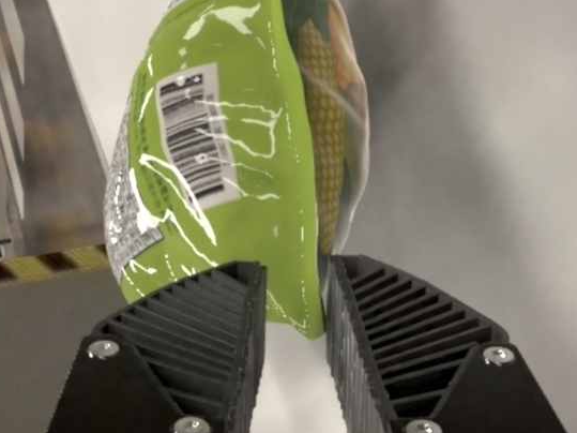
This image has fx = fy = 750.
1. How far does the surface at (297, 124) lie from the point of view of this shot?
about 7.3 inches
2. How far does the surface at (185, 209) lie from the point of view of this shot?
about 8.3 inches
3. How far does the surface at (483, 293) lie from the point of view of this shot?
about 9.7 inches
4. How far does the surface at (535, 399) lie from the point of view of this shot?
about 4.5 inches
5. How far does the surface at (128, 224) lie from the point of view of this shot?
about 9.1 inches
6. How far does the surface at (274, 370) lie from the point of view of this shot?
about 16.3 inches
